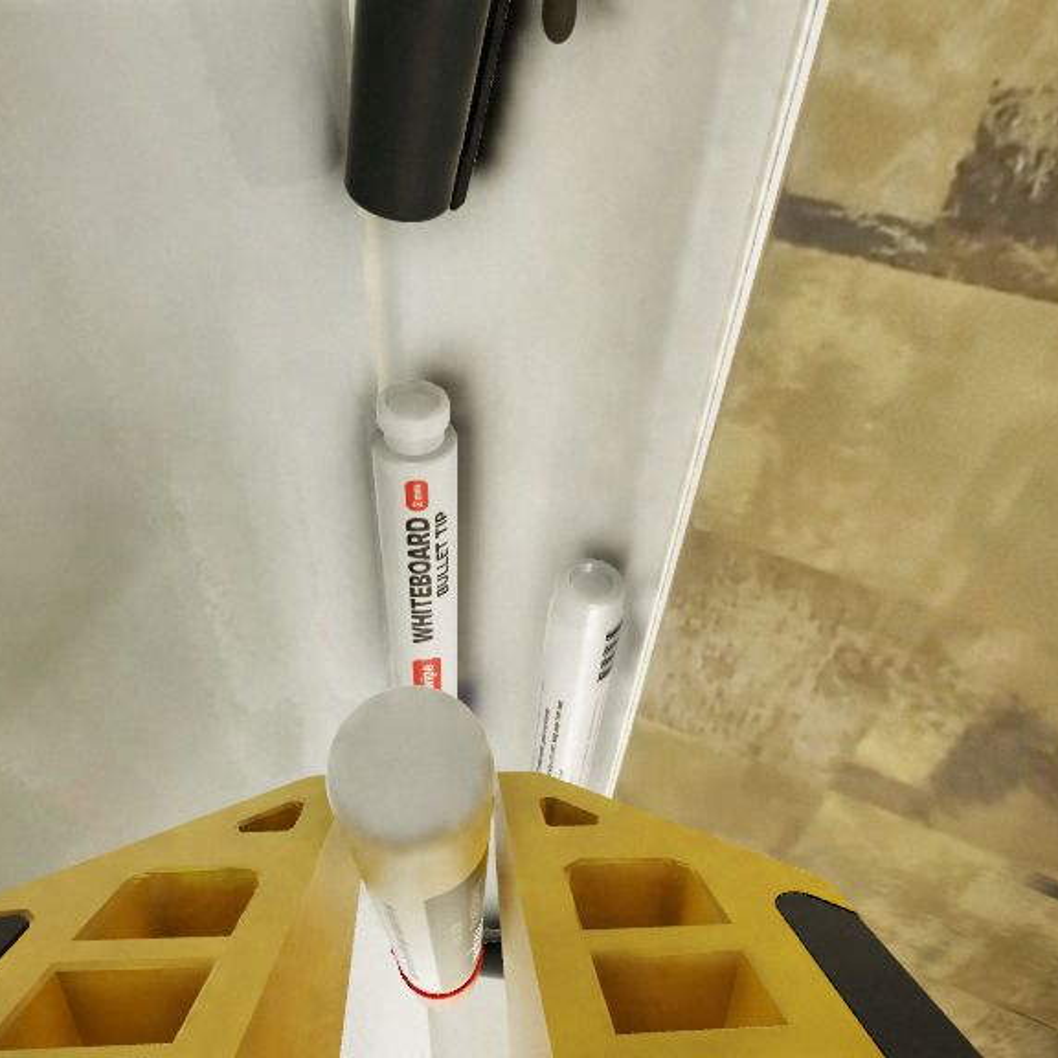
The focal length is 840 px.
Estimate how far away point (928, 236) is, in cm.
86.8
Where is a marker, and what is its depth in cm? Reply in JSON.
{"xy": [386, 766], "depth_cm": 7.3}
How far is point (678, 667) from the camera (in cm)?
146.7
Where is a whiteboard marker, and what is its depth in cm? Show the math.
Location: (570, 724)
Endpoints: (542, 663), (609, 678)
Apparent size = √((609 - 542)² + (678 - 663)²) = 69 px
Physical size ≈ 1.4 cm
Distance = focal length · physical size / apparent size = 840 · 1.4 / 69 = 17.0 cm
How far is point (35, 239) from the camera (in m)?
0.081
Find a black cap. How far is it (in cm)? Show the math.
Location: (419, 118)
Endpoints: (349, 105), (484, 113)
Apparent size = √((484 - 349)² + (113 - 105)²) = 135 px
Physical size ≈ 1.8 cm
Distance = focal length · physical size / apparent size = 840 · 1.8 / 135 = 11.2 cm
